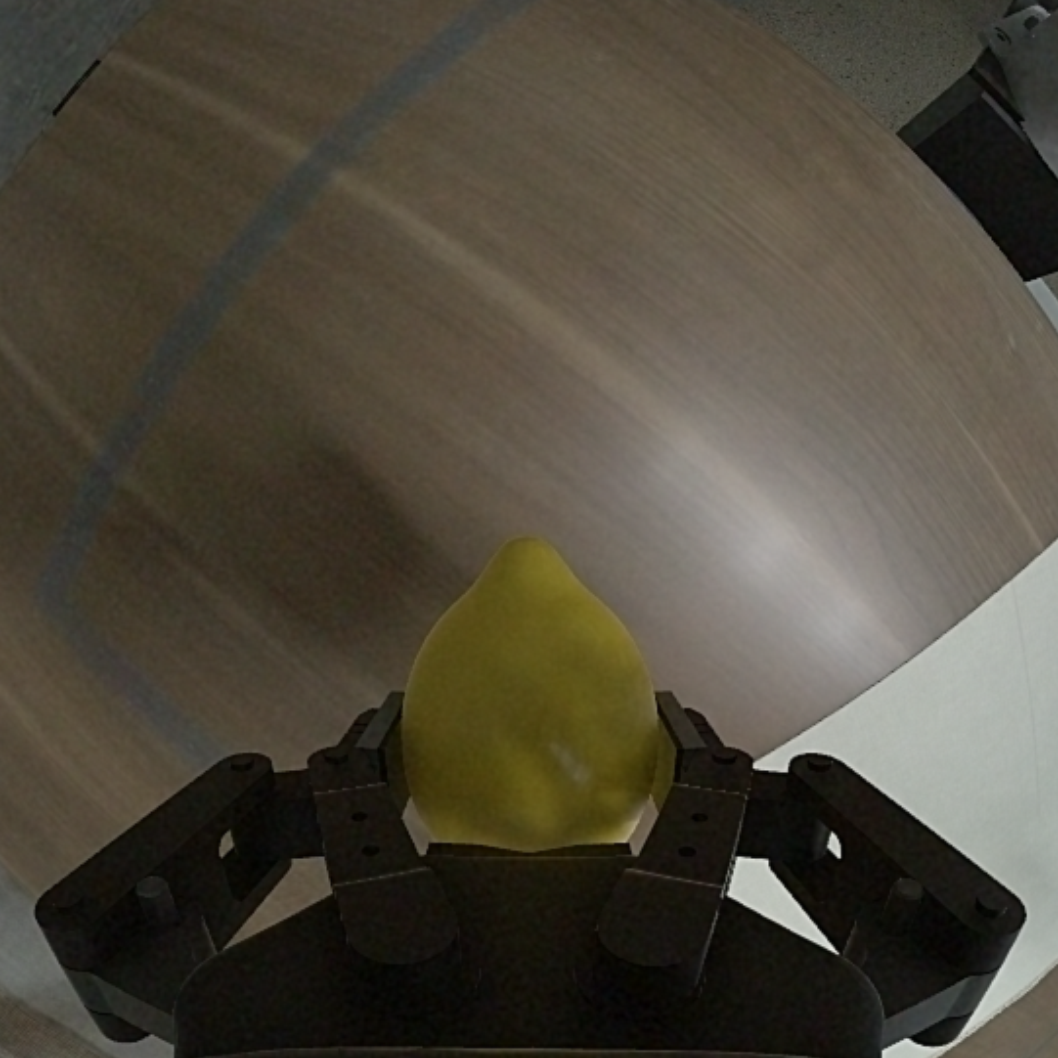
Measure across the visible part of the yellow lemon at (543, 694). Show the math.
Actual size: about 5.5 cm
Edge pixels: (404, 694), (654, 694)
Size in the image = 654 - 404 = 250 px
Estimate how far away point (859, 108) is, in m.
0.197
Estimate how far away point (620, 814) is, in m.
0.116
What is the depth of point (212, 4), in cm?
18.1
